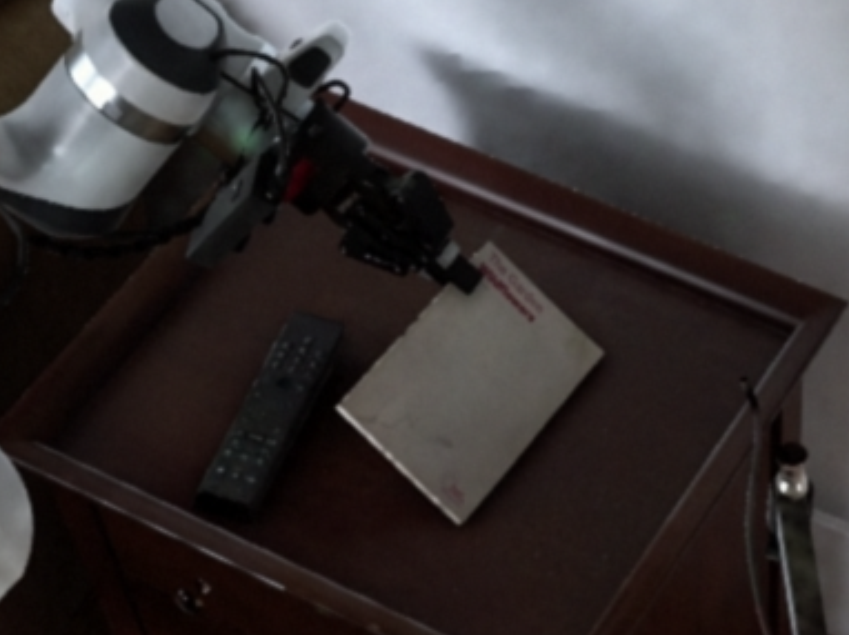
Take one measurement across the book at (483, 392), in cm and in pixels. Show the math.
Actual span: about 12.3 cm
Opposite edges: (410, 326), (533, 437)
Span in pixels = sqrt((533 - 410)^2 + (437 - 326)^2) = 166 px
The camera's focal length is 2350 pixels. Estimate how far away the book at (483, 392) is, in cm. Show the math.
Depth = focal length * actual span / span in pixels = 2350 * 12.3 / 166 = 174.1 cm
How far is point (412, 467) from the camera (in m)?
1.712
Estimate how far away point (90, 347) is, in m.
1.795
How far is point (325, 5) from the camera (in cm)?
205.0
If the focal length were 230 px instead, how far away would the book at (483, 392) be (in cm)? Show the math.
Depth = focal length * actual span / span in pixels = 230 * 12.3 / 166 = 17.0 cm
